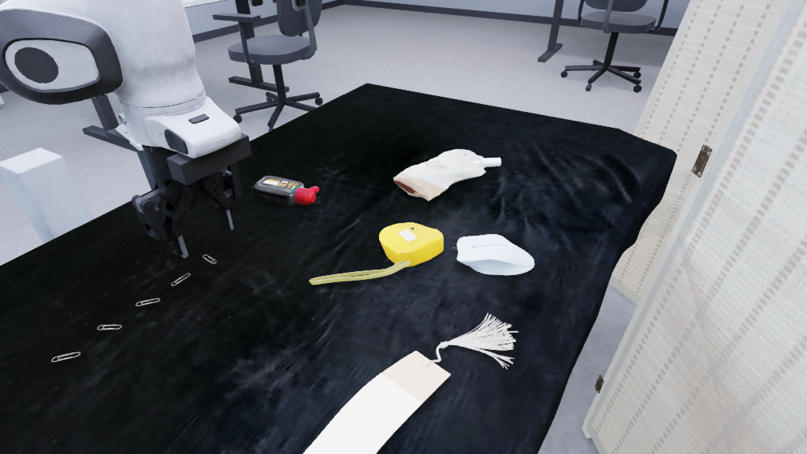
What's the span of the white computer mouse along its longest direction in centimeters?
10.1 cm
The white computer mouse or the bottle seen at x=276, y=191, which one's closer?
the white computer mouse
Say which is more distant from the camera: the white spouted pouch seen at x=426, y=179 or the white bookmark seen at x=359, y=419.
the white spouted pouch
